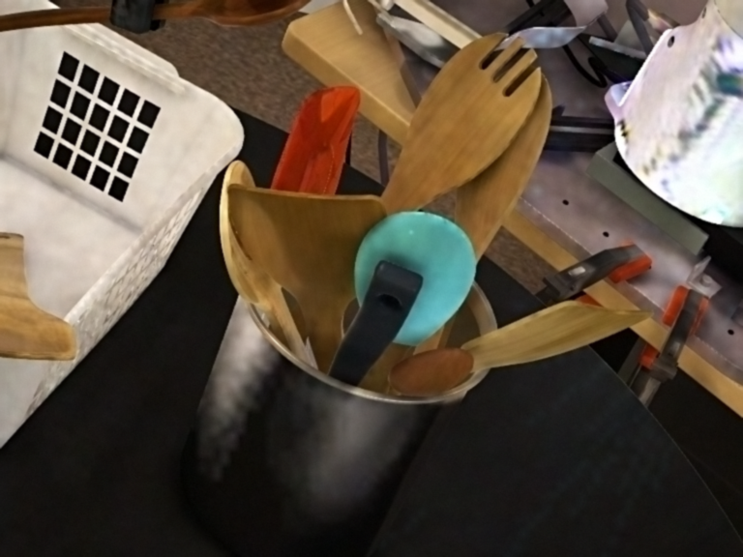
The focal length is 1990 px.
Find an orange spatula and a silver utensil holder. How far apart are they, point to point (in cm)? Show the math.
Orange spatula: pixel (325, 133), depth: about 107.7 cm
Silver utensil holder: pixel (254, 493), depth: about 109.5 cm
Gap across the image: about 20.0 cm
Depth gap = 109.5 - 107.7 = 1.8 cm
Distance = sqrt(gap across the image^2 + depth gap^2) = sqrt(20.0^2 + 1.8^2) = 20.1 cm
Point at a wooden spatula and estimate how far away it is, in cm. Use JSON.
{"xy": [317, 238], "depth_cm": 96.1}
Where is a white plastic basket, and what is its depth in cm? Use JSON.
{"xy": [104, 267], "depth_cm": 126.4}
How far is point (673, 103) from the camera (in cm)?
148.5
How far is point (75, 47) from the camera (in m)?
1.258
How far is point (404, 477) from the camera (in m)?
1.100
